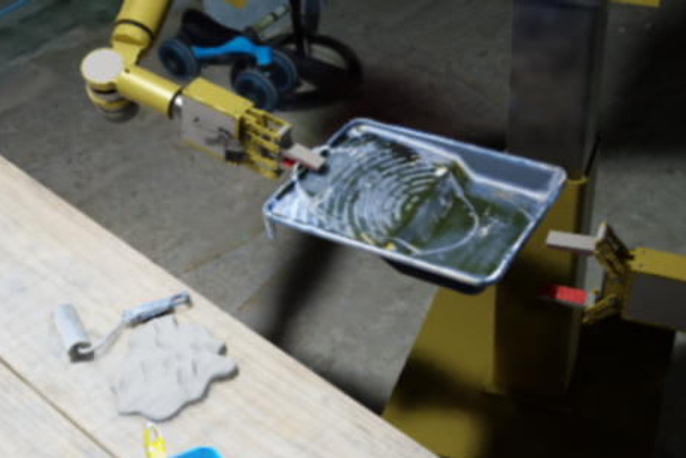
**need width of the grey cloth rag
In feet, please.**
0.5 feet

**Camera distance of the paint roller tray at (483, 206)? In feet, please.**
4.8 feet

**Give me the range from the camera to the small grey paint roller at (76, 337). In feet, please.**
5.0 feet

